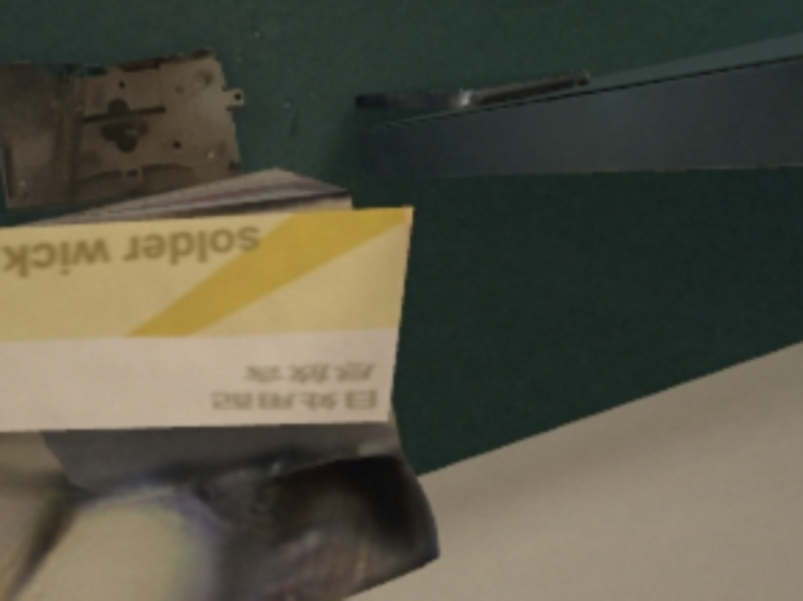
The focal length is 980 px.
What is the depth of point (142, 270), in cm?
40.5
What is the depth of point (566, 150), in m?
0.38
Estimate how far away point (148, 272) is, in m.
0.41
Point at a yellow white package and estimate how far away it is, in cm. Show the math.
Pixel: (78, 289)
Edges: (146, 222), (157, 426)
Apparent size = √((157 − 146)² + (426 − 222)²) = 204 px
Actual size ≈ 8.5 cm
Depth = focal length × actual size / apparent size = 980 × 8.5 / 204 = 40.8 cm
